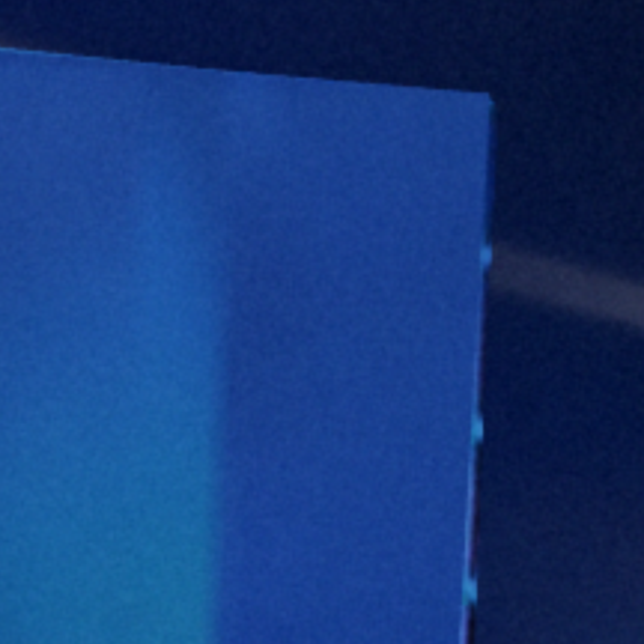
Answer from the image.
Q1. Along the viewing direction, how far away is the empty blue plastic bin at (198, 526)?
A: 16.1 inches B: 8.4 inches C: 4.3 inches
A1. C

Q2. Is point (469, 442) or is point (210, 108) the farther one from the camera?
A: point (469, 442) B: point (210, 108)
A2. A

Q3. What's the camera depth reading for point (457, 606)?
A: 9.6 inches B: 3.0 inches C: 5.3 inches D: 1.7 inches
A3. C

Q4. Depth to point (350, 588), please.
A: 4.9 inches B: 8.5 inches C: 2.8 inches D: 1.6 inches
A4. A

Q5. How far away from the viewer does point (201, 398) sit?
A: 0.9 inches B: 1.5 inches C: 2.5 inches D: 4.3 inches
A5. D

Q6. How far away does point (168, 362) sit from the point where this was shot?
A: 4.2 inches B: 8.6 inches
A6. A

